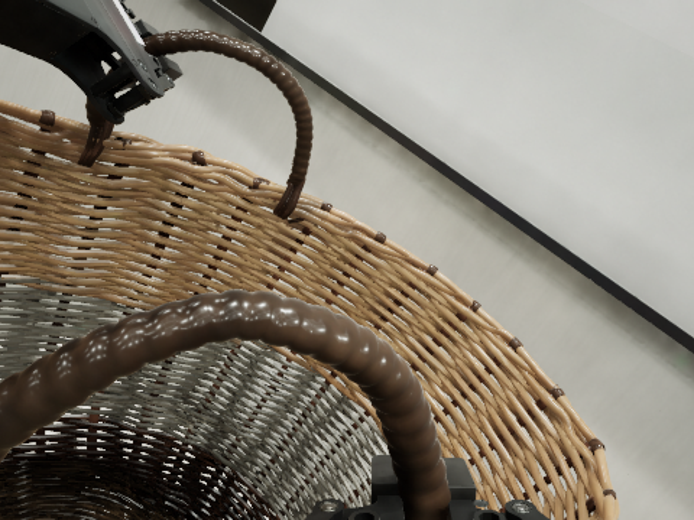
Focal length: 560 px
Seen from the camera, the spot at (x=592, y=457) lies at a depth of 0.312 m.
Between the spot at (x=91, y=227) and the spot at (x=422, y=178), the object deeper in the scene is the spot at (x=422, y=178).
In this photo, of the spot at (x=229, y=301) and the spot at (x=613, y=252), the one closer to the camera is the spot at (x=229, y=301).
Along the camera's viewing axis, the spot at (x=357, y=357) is 0.126 m out.
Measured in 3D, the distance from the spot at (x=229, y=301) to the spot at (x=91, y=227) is 0.288 m.
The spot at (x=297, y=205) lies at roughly 0.375 m from the camera.
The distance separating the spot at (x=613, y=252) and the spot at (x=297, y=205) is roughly 0.319 m.
